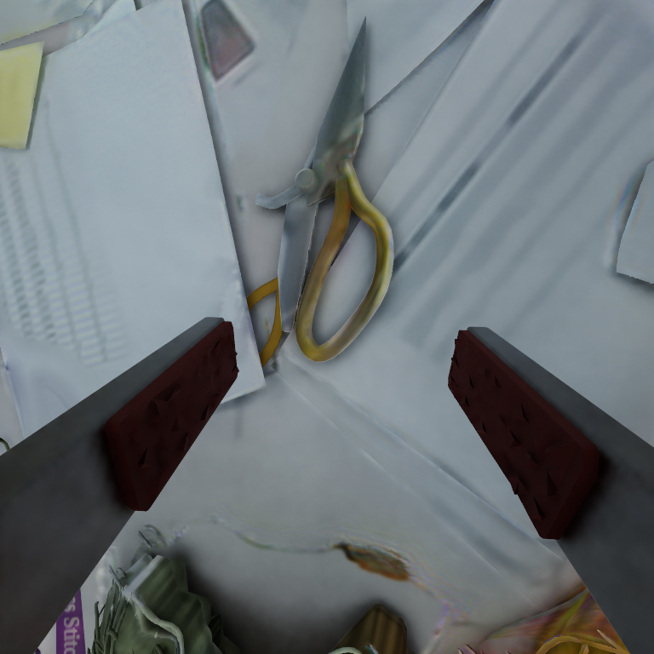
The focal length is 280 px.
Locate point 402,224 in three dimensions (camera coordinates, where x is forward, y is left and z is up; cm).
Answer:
(17.9, -4.8, 6.5)

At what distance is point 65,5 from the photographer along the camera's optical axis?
219 mm

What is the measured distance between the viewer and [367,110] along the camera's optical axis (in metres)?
0.18

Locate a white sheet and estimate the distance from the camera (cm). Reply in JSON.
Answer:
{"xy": [481, 530], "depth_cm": 17.3}

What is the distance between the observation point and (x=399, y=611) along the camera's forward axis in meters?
0.18

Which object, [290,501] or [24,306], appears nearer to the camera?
[290,501]

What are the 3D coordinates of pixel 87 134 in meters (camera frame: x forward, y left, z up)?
(0.212, 0.181, 0.145)

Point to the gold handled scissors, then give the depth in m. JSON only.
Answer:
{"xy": [318, 180], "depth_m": 0.181}

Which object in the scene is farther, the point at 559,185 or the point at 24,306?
the point at 24,306

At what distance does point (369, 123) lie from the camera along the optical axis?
185 mm

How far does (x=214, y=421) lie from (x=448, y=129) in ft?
0.81

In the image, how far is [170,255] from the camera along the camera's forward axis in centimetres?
20.0

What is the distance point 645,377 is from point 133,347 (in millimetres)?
327

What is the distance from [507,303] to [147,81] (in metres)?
0.29

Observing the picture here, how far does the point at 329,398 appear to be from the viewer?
0.616 ft

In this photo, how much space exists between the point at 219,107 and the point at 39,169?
15.3cm

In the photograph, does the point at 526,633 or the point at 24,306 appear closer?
the point at 526,633

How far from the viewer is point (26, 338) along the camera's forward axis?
22.2cm

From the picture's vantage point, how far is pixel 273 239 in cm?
19.4
